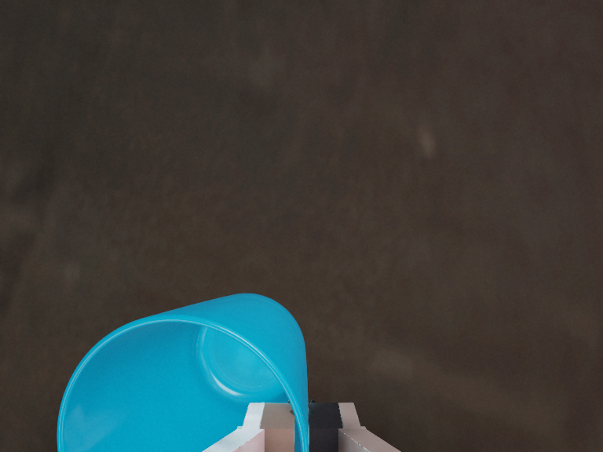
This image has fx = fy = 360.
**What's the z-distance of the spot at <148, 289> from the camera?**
roughly 229 mm

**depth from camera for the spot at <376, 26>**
roughly 213 mm

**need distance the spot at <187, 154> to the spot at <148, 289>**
roughly 90 mm

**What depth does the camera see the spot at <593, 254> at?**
roughly 203 mm

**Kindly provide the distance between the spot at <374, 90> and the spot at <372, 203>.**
roughly 67 mm

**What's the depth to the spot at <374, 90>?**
roughly 214 mm

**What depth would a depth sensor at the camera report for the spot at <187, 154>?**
roughly 225 mm

